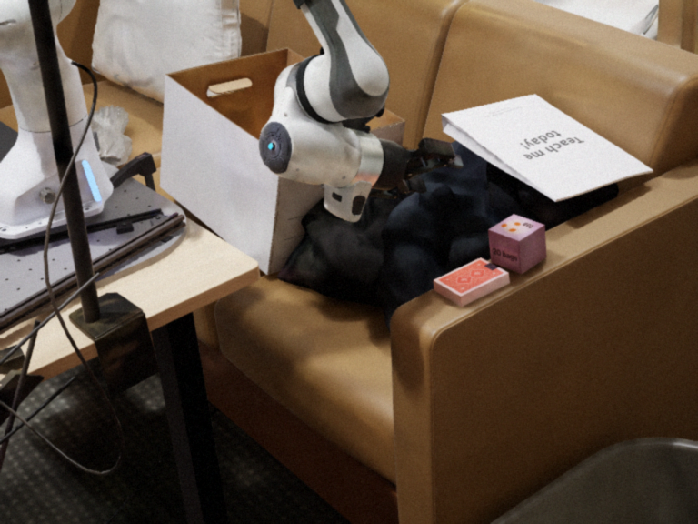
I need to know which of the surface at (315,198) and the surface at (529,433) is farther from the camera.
The surface at (315,198).
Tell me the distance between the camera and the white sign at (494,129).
227cm.
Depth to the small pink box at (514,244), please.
199cm.
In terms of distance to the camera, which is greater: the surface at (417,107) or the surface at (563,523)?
The surface at (417,107).
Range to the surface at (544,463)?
220cm.
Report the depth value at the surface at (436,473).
203cm.
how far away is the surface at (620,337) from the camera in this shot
219cm.
